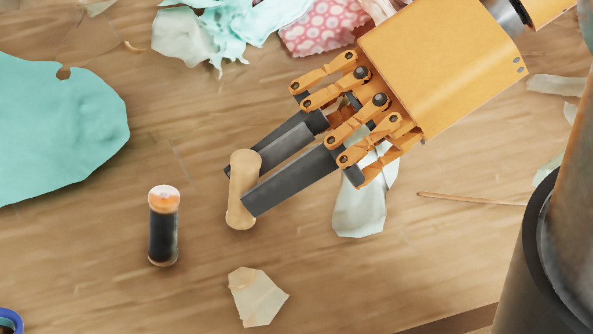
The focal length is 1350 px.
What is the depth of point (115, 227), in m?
0.938
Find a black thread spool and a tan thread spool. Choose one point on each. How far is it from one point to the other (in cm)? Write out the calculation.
Black thread spool: pixel (163, 203), depth ≈ 87.6 cm
Tan thread spool: pixel (241, 216), depth ≈ 92.1 cm
Difference in the image plane ≈ 4.9 cm
Depth difference = 92.1 − 87.6 = 4.5 cm
Distance = √(difference in the image plane² + depth difference²) = √(4.9² + 4.5²) = 6.7 cm
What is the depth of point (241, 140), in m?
1.011
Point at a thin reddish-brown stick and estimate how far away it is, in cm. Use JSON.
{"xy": [458, 198], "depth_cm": 98.1}
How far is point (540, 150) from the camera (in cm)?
102.9
